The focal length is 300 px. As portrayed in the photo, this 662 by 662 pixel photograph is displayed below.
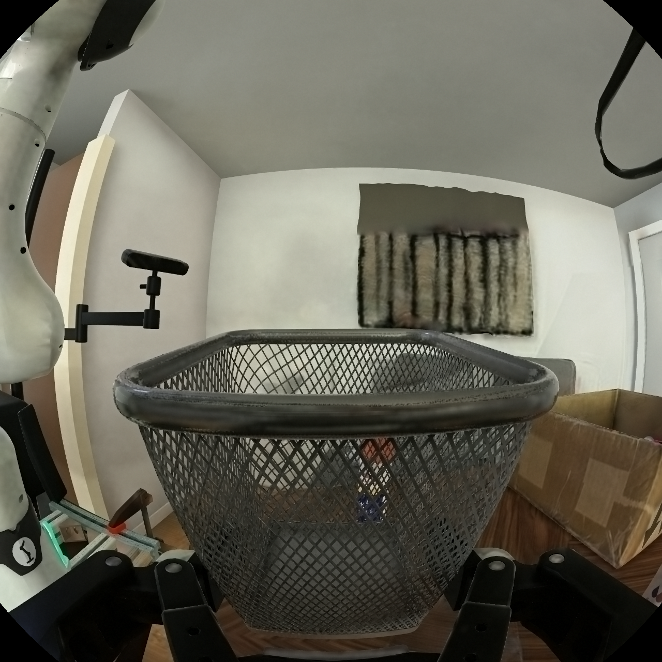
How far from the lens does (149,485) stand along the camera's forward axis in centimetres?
133.1

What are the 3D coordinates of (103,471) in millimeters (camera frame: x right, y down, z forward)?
(-1095, 677, 1007)

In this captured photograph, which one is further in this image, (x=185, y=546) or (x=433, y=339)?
(x=185, y=546)

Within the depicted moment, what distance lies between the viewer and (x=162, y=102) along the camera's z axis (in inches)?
42.47

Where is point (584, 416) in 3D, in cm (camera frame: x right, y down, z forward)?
(35.4, 12.0, 29.3)

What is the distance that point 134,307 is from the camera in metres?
1.307

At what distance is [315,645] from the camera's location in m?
0.101

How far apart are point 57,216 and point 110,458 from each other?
1.190 metres

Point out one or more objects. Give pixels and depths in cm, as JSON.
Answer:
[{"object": "grey mesh basket", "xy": [352, 574], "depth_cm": 5.5}]

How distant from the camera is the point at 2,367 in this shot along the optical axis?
0.143m

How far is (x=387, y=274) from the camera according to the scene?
189.1 cm

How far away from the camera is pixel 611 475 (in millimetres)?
138

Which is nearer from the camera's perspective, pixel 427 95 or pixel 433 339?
pixel 433 339

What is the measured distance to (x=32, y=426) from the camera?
0.313m

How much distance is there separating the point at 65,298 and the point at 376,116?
5.807ft

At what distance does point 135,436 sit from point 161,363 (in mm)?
1678

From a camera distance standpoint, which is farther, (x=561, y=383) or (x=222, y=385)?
(x=561, y=383)

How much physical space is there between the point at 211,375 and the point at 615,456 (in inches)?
11.11
